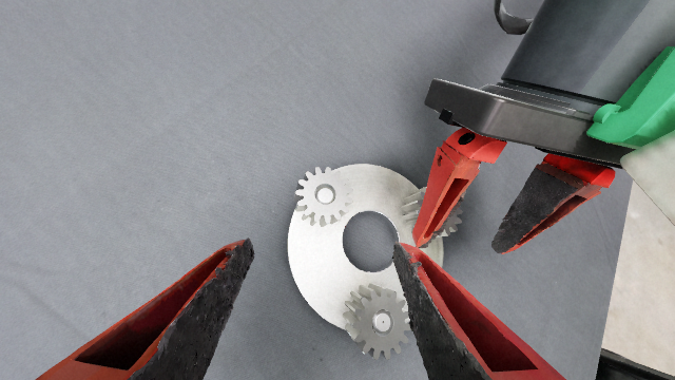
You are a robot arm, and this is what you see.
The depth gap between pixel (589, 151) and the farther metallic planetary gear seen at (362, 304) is 2.4 inches.
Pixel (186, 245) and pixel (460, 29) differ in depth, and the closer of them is pixel (186, 245).
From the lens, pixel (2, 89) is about 6.3 inches away.
